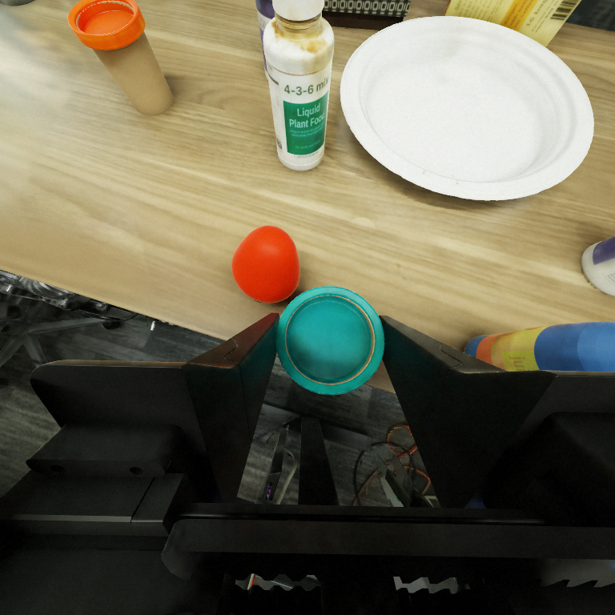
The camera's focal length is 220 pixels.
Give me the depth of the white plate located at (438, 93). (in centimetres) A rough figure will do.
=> About 22 centimetres from the camera.
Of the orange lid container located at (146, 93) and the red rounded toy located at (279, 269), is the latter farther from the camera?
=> nope
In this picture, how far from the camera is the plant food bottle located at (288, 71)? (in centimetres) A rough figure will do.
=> I'd say 13 centimetres.
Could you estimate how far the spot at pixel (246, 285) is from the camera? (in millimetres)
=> 131 millimetres.
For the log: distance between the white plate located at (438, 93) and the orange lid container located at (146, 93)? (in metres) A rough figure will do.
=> Somewhere around 0.27 metres.
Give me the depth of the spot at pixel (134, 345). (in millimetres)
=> 1199 millimetres.
